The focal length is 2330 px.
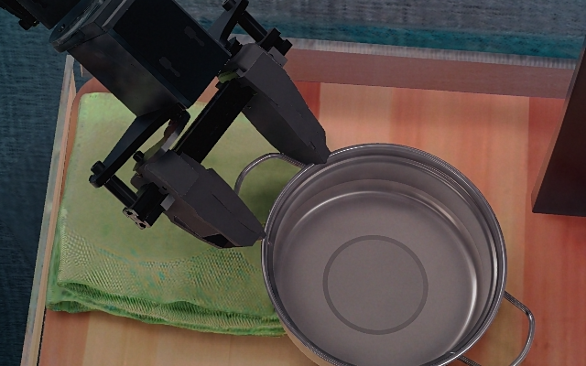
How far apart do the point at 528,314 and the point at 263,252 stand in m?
0.108

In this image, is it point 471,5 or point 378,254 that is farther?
point 471,5

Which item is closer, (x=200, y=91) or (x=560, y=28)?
(x=200, y=91)

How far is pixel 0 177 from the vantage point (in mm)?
1151

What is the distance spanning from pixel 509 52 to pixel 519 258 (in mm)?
117

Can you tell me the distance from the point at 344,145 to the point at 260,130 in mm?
72

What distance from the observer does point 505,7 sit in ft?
3.343

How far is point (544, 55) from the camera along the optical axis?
41.19 inches

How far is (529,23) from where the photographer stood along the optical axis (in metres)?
1.027

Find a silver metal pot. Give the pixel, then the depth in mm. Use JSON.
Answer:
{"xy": [387, 244], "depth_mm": 952}

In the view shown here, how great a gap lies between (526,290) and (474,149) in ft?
0.231

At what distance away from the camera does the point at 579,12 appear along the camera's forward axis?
3.344 ft

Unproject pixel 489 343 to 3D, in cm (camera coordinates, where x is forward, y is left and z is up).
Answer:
(95.2, -8.0, -6.6)

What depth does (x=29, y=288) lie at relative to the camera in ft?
4.066

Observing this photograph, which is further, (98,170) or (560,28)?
(560,28)

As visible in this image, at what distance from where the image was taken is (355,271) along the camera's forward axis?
0.947 meters

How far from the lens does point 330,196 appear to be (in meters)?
0.957

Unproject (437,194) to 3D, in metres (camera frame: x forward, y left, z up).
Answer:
(0.952, -0.059, -0.005)
